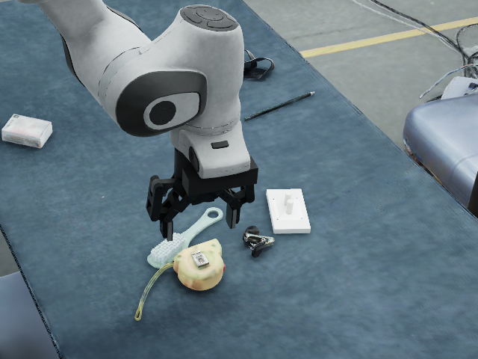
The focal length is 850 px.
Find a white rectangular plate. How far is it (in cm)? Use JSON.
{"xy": [281, 217], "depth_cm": 137.9}
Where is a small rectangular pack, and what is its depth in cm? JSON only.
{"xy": [27, 127], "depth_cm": 149.0}
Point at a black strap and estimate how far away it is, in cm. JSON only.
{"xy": [255, 72], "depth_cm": 172.0}
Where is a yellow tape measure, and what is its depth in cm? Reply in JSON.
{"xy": [208, 263], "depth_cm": 124.6}
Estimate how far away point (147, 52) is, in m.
0.954
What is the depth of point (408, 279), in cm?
130.5
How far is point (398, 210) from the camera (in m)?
1.429
